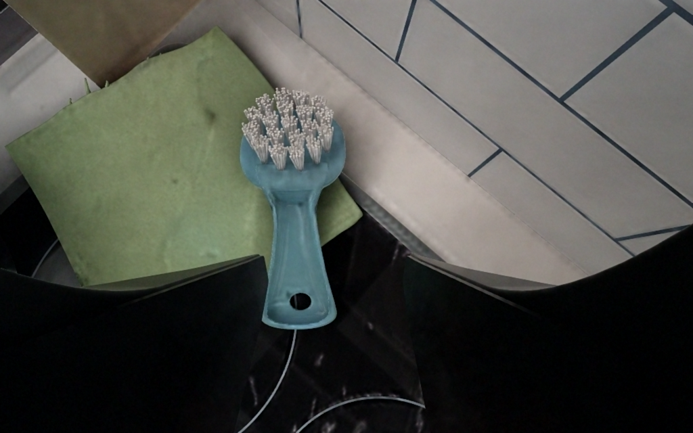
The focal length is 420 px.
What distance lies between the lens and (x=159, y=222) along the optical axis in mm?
163

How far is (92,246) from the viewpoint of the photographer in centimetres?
16.0

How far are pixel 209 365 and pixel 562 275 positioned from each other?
154mm

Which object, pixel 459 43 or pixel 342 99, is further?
pixel 342 99

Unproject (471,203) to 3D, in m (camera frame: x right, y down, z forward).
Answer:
(0.054, -0.006, 0.182)

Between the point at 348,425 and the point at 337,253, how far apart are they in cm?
6.5

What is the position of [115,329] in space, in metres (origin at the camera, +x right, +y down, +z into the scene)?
(-0.026, 0.013, 0.047)

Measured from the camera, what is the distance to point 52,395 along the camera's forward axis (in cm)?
3.8

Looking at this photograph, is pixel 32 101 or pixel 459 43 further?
pixel 32 101

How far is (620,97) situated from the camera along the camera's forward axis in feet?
0.322

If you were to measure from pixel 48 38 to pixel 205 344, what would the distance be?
13.4cm

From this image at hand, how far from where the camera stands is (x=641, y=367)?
0.099 feet

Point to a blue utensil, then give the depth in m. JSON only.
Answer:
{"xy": [281, 147], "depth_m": 0.143}

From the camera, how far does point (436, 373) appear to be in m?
0.086

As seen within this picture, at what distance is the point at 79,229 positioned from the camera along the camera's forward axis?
0.528ft

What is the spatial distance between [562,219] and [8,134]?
0.229 metres

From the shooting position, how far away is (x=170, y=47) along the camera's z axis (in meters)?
0.184

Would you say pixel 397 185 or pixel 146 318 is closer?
pixel 146 318
